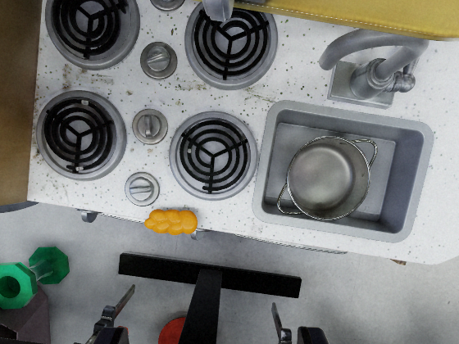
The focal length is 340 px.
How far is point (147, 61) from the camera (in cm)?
49.1
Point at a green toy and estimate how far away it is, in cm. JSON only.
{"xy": [15, 282], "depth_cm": 98.7}
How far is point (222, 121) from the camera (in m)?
0.51
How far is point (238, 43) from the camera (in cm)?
48.9
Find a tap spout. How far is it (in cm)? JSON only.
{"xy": [363, 36], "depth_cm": 31.5}
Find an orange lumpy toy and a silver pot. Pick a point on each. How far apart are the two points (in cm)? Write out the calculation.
Orange lumpy toy: at (161, 224), depth ≈ 51.3 cm
Silver pot: at (330, 195), depth ≈ 59.0 cm
Difference across the image ≈ 28.5 cm
Depth difference = 59.0 - 51.3 = 7.7 cm
Straight-line distance = √(difference across the image² + depth difference²) = √(28.5² + 7.7²) = 29.5 cm
